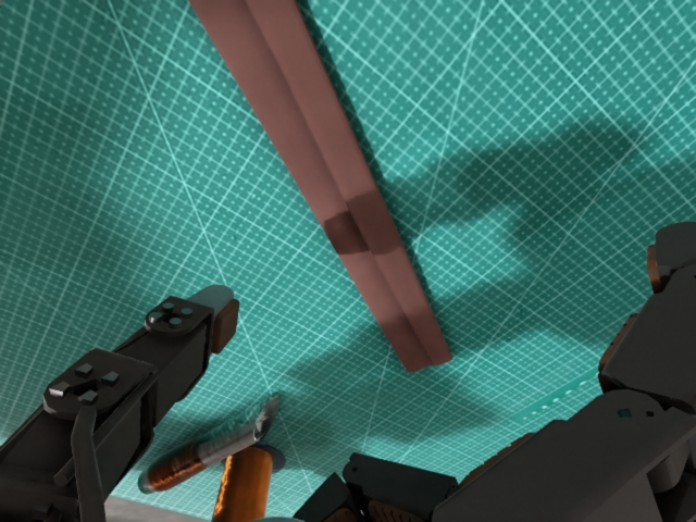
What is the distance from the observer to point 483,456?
1.166 feet

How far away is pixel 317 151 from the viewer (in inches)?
7.31

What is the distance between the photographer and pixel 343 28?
0.161 m

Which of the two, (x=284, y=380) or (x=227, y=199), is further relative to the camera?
(x=284, y=380)

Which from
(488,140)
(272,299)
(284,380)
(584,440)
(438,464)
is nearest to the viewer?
(584,440)

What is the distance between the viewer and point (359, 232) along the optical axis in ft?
0.692

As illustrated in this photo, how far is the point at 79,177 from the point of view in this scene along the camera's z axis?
0.198 meters

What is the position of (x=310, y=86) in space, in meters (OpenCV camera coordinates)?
(-0.016, -0.074, 0.166)

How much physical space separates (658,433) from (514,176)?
15.2cm

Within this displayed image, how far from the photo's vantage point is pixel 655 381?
7.7 cm

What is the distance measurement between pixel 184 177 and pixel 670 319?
7.79 inches

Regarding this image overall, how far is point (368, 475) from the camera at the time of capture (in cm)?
15.3

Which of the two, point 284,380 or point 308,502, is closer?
point 308,502

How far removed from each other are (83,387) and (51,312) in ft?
0.623

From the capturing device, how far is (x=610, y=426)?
0.240 feet

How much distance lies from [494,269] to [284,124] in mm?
144

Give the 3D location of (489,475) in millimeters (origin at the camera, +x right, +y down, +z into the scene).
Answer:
(27, 42, 76)
